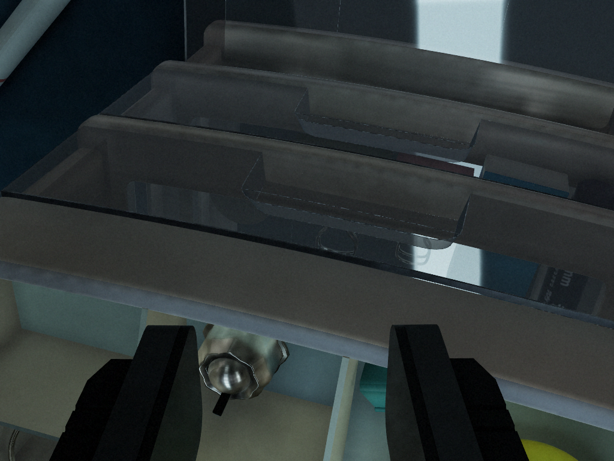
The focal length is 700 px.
At what distance from the camera does the point at 22,14 appear? Round it.
36 centimetres
Which one's nearer, the point at 416,346 or the point at 223,235?
The point at 416,346
I'm checking: the point at 96,356 further than 13 centimetres from the camera? Return a boolean.
True
From where this photo was taken, how far away is the point at 330,58? Round it.
34 centimetres
Depth to the point at 450,400, please. Round it.
9 centimetres
From the viewpoint of this shot, is the point at 297,406 under 36 centimetres away? Return a boolean.
True
